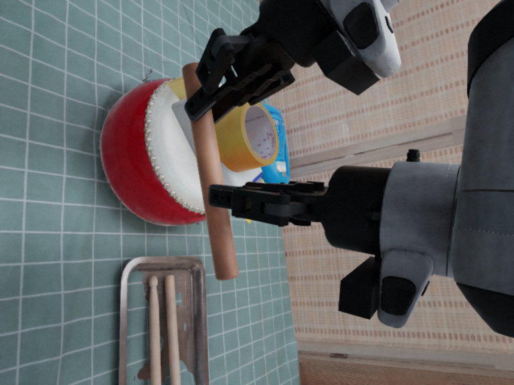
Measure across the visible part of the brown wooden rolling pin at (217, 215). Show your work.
True size: about 17.9 cm
Edge pixels: (200, 117), (228, 279)
Apparent size = sqrt((228 - 200)^2 + (279 - 117)^2) = 164 px
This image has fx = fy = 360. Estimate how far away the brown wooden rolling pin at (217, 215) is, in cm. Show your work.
Depth = focal length * true size / apparent size = 360 * 17.9 / 164 = 39.3 cm
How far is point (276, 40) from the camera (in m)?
0.32
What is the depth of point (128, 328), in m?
0.54
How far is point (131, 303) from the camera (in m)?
0.55
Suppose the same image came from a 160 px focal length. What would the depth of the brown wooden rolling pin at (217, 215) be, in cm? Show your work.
Depth = focal length * true size / apparent size = 160 * 17.9 / 164 = 17.5 cm
